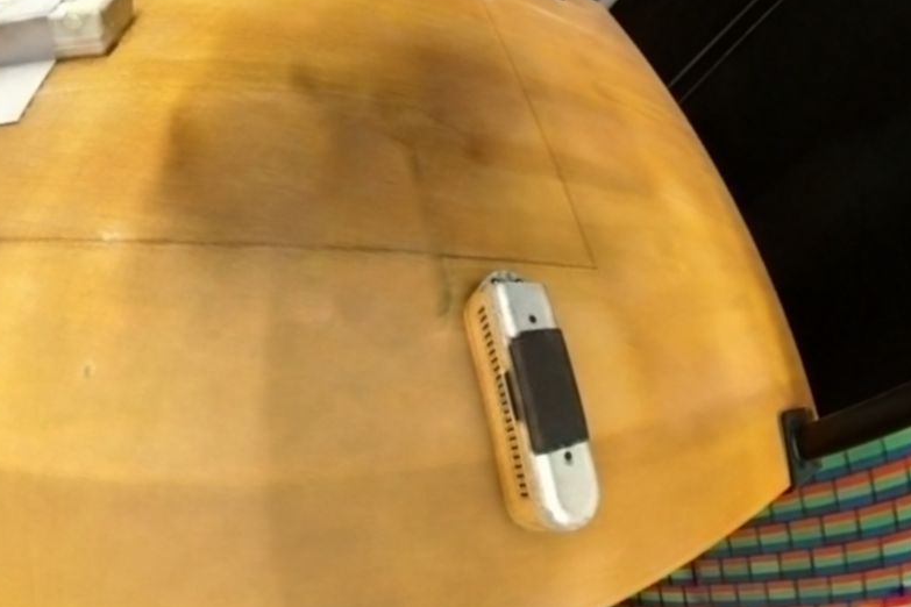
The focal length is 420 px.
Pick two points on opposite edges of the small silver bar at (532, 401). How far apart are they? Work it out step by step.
True size: about 3.1 cm
Edge pixels: (486, 411), (579, 391)
Size in pixels = sqrt((579 - 486)^2 + (411 - 391)^2) = 95 px
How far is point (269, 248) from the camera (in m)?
0.128
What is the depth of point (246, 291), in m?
0.118
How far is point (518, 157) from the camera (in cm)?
20.8
